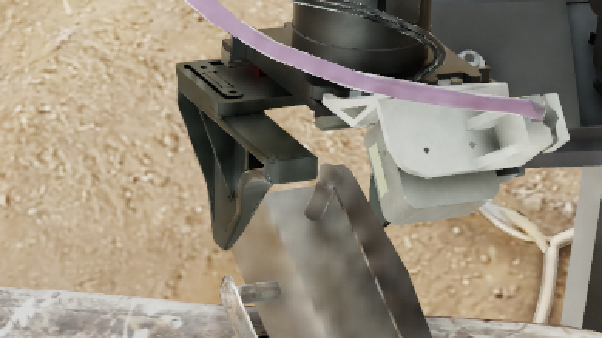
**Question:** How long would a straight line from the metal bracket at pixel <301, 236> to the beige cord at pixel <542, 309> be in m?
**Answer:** 0.9 metres

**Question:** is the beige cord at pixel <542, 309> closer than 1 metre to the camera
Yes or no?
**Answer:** no

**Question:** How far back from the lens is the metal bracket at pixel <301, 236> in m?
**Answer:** 1.3 metres

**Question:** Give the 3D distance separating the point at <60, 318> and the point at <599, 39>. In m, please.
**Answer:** 0.3 metres

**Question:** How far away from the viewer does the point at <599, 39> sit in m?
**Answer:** 1.3 metres

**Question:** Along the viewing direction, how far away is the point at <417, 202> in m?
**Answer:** 1.1 metres

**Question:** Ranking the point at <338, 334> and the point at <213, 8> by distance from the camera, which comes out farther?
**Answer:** the point at <338, 334>

